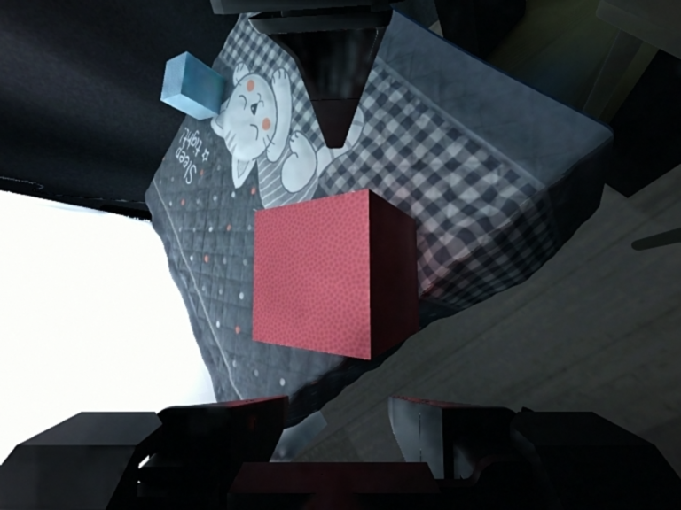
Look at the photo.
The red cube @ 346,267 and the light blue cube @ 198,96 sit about 0.397m from each other.
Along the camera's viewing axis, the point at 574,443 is 0.074m out.
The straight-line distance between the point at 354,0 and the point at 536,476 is 0.144m.
